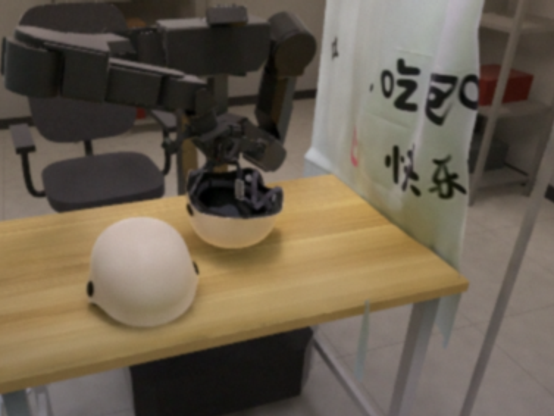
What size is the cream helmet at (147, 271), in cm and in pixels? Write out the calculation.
Real size: about 22.0 cm
Endpoints: (89, 271), (198, 271)
Size in the image = 198 - 89 = 109 px
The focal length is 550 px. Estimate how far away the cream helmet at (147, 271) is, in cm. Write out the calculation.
Depth = focal length * real size / size in the image = 550 * 22.0 / 109 = 111.0 cm
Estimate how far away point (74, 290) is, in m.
1.179
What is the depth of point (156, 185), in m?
2.227
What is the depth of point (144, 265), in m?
1.052
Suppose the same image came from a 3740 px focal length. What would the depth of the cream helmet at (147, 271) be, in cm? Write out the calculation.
Depth = focal length * real size / size in the image = 3740 * 22.0 / 109 = 754.9 cm
